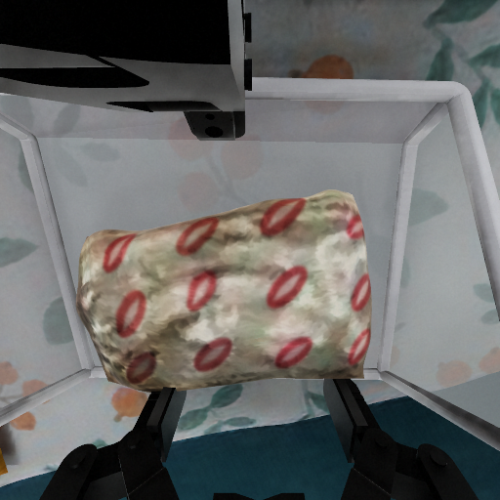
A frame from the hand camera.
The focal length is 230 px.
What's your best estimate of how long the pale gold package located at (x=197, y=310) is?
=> Approx. 143 millimetres
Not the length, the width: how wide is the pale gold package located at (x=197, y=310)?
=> Approx. 87 millimetres
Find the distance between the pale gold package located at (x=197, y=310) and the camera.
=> Approx. 104 millimetres
